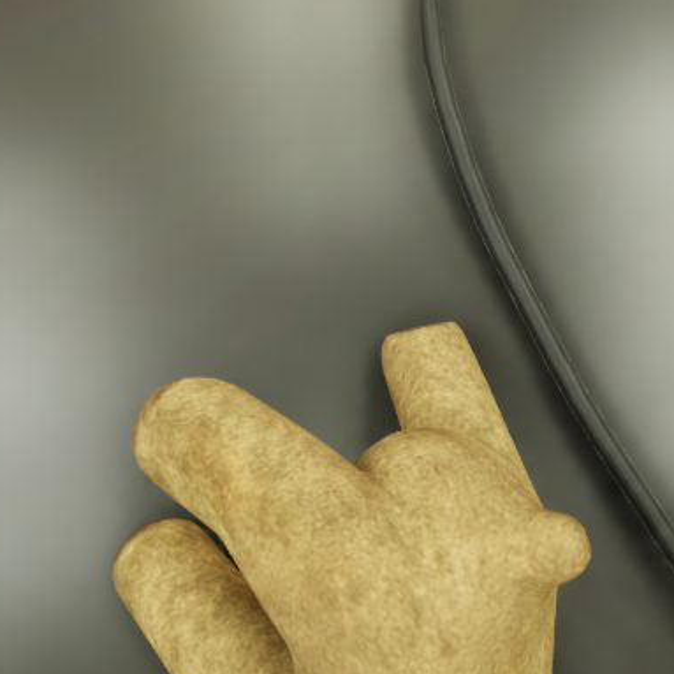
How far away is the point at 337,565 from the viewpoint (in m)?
0.098

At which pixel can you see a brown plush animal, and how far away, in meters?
(354, 613), 0.095 meters

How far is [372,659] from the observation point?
0.312 feet

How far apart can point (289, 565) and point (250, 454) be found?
0.079ft

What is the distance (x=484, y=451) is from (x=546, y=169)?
0.114 meters

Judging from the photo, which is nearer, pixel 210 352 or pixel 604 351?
pixel 604 351

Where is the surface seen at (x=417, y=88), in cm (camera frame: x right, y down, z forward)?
(2.9, -8.4, 19.5)

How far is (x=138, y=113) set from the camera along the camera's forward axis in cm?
21.0

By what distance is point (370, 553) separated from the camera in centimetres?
9.8

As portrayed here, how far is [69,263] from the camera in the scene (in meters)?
0.206

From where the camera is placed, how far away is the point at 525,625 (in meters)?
0.097

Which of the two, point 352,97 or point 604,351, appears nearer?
point 604,351

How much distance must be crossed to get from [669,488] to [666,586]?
0.099 feet

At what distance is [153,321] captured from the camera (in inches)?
7.81

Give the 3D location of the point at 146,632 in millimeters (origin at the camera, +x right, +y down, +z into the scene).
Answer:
(-47, 78, 160)

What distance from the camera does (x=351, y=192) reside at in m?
0.194

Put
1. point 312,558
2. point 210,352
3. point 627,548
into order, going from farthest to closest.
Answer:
point 210,352, point 627,548, point 312,558

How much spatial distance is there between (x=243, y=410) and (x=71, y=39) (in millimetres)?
161
